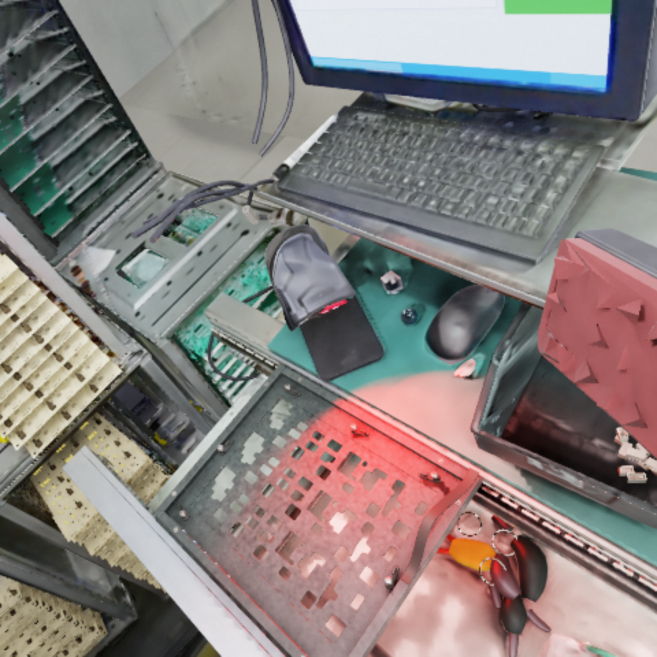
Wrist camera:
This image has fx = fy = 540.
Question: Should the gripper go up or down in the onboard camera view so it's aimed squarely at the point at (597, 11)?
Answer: Up

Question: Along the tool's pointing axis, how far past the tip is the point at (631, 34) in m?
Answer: About 0.341 m

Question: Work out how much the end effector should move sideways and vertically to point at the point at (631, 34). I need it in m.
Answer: Right by 0.280 m and up by 0.039 m

